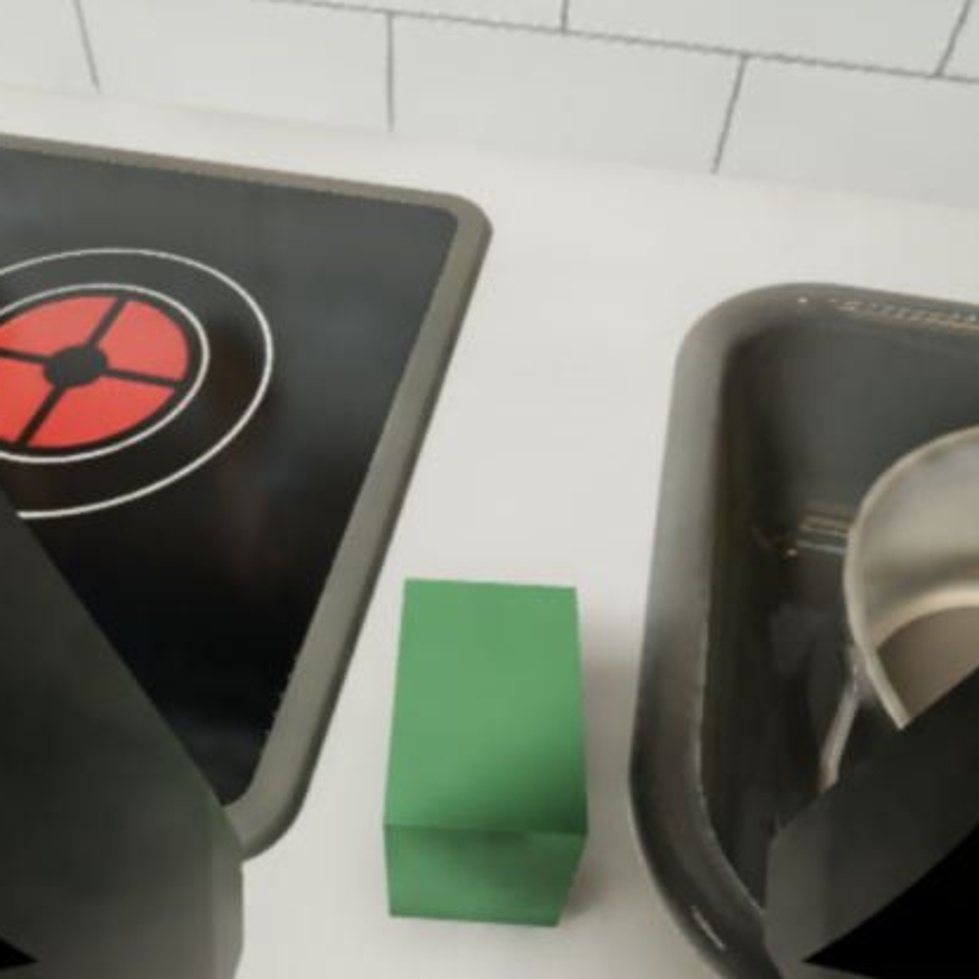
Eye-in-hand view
the spot at pixel (685, 682) sideways correction: right: 0.04 m
Image vertical correction to aim the fingers at the spot at pixel (383, 555): up
end effector tip to the green block distance: 0.03 m
the spot at pixel (383, 555) left/right of gripper: left
